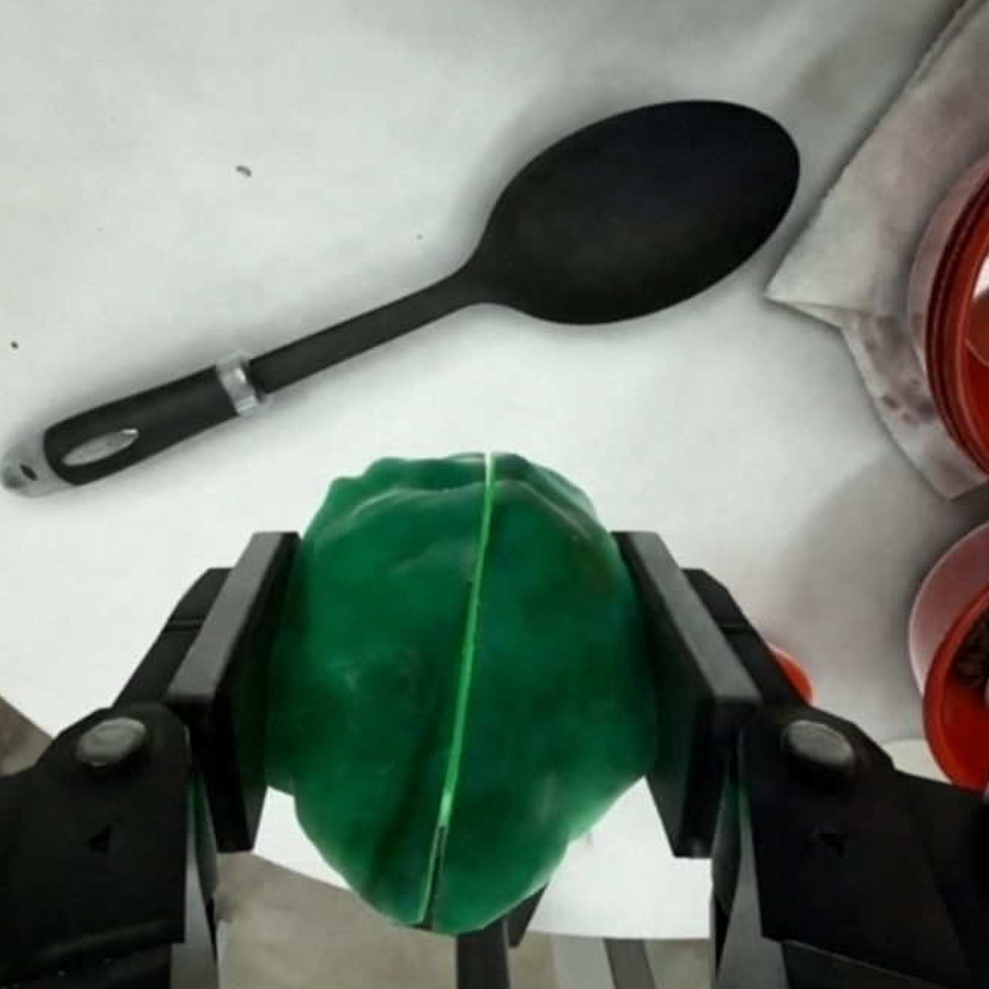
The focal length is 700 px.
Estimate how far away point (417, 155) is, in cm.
27.2
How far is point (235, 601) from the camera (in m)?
0.083
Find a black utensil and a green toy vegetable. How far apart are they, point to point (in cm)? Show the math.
Black utensil: pixel (696, 197), depth ≈ 25.8 cm
Green toy vegetable: pixel (384, 556), depth ≈ 8.6 cm
Difference across the image ≈ 14.3 cm
Depth difference = 25.8 - 8.6 = 17.2 cm
Distance = sqrt(difference across the image^2 + depth difference^2) = sqrt(14.3^2 + 17.2^2) = 22.4 cm
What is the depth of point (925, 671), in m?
0.299
